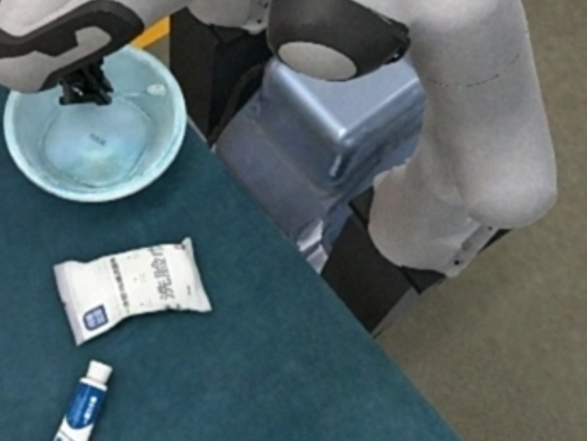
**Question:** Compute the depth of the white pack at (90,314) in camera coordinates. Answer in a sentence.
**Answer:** From where the picture was taken, the white pack at (90,314) is about 115 cm away.

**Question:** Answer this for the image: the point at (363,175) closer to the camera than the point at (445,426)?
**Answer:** no

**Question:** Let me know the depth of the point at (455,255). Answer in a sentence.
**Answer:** As far as I can tell, the point at (455,255) is 127 cm from the camera.

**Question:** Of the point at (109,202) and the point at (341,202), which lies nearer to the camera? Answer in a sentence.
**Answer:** Measured from the camera, the closer of the point at (109,202) and the point at (341,202) is the point at (109,202).

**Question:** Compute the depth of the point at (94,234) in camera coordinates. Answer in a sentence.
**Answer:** The depth at the point at (94,234) is 122 cm.

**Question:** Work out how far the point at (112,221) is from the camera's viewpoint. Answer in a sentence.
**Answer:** The range from the camera to the point at (112,221) is 123 cm.

